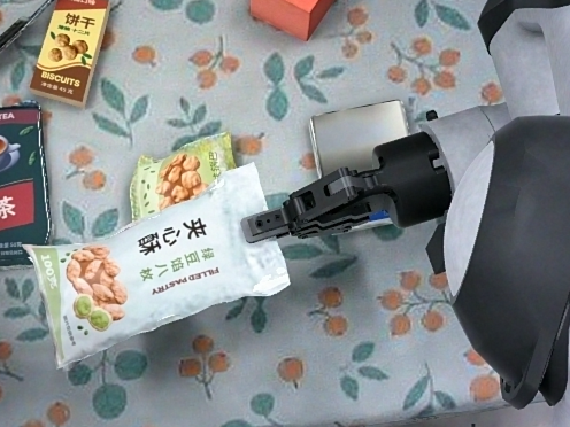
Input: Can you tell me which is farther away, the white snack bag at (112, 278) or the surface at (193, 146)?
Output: The surface at (193, 146) is the farther one.
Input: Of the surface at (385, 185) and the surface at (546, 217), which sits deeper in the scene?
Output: The surface at (385, 185) is further.
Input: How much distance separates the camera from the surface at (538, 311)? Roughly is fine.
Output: Around 38 centimeters.
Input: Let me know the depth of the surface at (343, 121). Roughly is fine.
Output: It's roughly 105 centimeters from the lens.
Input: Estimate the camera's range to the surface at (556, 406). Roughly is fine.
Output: Estimated at 41 centimeters.
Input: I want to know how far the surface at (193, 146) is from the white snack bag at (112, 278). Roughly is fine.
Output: Somewhere around 23 centimeters.
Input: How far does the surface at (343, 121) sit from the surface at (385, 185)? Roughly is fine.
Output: Just about 22 centimeters.
